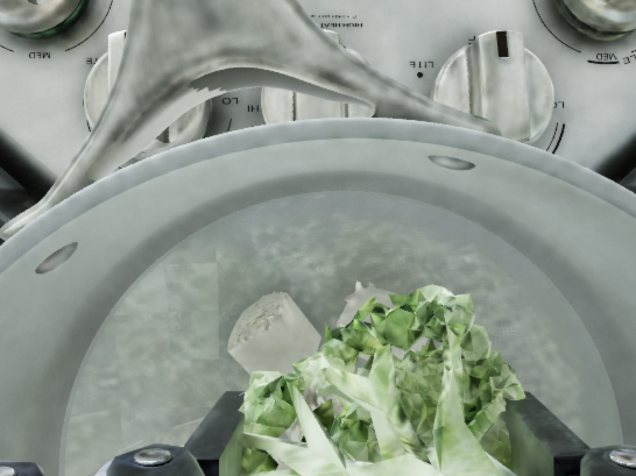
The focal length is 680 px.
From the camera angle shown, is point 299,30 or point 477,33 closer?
point 299,30

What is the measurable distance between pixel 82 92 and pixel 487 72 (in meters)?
0.152

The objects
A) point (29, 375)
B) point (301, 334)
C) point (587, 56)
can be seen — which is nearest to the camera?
point (29, 375)

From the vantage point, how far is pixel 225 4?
129 mm

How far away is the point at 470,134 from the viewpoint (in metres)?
0.121

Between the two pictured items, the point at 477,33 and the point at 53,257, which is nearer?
the point at 53,257

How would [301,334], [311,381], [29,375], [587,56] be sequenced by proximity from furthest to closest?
[587,56] → [301,334] → [29,375] → [311,381]

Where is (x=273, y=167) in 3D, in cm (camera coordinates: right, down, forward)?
(-1.1, -1.7, 16.7)

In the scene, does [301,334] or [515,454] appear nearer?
[515,454]

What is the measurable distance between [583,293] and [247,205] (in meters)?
0.107

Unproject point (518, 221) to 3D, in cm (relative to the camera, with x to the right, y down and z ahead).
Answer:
(5.9, -0.5, 19.9)

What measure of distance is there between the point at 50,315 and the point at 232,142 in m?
0.089

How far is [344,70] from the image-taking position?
130 mm

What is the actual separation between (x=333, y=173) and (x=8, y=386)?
0.344ft

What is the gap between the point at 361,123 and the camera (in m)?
0.121

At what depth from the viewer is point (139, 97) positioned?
0.130 meters

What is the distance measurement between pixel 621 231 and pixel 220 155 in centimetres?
8.1

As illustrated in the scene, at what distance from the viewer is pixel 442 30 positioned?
10.37 inches

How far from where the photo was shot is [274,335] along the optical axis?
208 millimetres

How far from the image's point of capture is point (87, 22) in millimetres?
265

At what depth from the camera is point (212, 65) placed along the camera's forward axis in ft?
0.430

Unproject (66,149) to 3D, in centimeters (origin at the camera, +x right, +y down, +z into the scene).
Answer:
(-9.6, -3.4, 26.3)

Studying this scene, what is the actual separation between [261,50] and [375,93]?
23mm
